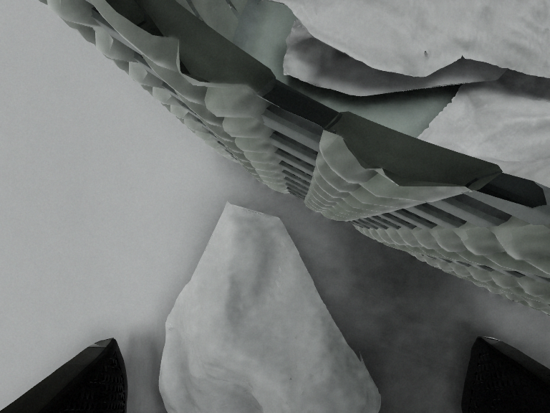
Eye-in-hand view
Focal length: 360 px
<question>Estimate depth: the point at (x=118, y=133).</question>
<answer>102 millimeters</answer>
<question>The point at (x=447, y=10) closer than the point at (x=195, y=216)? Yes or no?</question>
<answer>yes</answer>
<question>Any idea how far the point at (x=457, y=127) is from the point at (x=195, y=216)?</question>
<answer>74 millimeters</answer>
